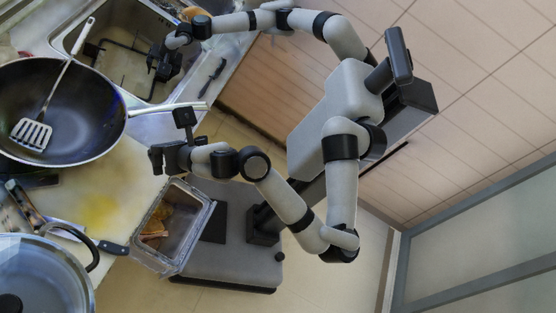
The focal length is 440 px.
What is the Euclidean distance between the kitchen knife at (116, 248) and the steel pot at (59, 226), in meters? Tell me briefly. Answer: Just about 0.18m.
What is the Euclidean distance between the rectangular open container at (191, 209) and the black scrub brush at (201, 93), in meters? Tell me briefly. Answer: Just about 0.37m.
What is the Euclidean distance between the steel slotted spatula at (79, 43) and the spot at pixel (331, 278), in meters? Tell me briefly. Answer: Just about 1.66m.
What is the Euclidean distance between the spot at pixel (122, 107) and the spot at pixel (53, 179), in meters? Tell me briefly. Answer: Just about 0.24m.
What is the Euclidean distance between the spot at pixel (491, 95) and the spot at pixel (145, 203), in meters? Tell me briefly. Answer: Just about 1.47m.
